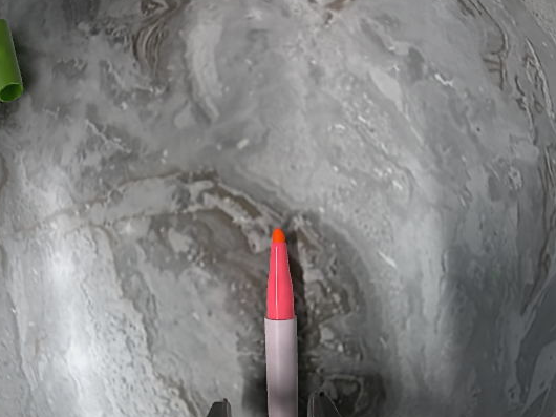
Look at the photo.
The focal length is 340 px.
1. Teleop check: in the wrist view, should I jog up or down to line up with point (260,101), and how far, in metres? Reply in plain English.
Aligning the fingers with point (260,101), as seen in the wrist camera, takes a vertical move of 0.081 m up.
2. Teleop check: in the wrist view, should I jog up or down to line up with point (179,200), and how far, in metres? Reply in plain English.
Aligning the fingers with point (179,200), as seen in the wrist camera, takes a vertical move of 0.052 m up.
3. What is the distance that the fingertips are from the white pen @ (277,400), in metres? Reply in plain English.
The straight-line distance between the gripper tips and the white pen @ (277,400) is 0.006 m.
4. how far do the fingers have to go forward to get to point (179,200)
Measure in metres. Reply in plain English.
The approach-axis offset between the TCP and point (179,200) is 0.042 m.
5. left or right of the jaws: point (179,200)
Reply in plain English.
With the gripper as reference, point (179,200) sits to the left.
